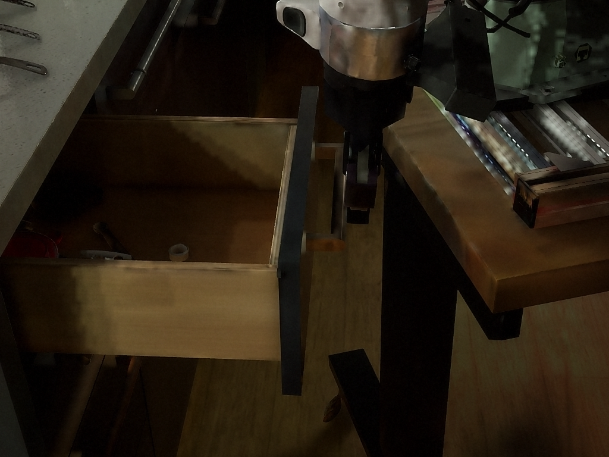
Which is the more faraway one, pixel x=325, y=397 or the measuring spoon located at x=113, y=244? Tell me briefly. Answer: pixel x=325, y=397
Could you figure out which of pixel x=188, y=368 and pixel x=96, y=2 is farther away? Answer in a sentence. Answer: The more distant is pixel x=188, y=368.
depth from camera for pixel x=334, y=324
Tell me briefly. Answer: Roughly 1.93 m from the viewpoint.
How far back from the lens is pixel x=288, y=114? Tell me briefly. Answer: Maybe 2.72 m.
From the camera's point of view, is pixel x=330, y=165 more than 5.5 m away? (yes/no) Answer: no
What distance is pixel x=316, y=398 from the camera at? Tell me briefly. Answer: Depth: 1.75 m.
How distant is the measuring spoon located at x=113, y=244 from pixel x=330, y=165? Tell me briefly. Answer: 1.60 m or so.
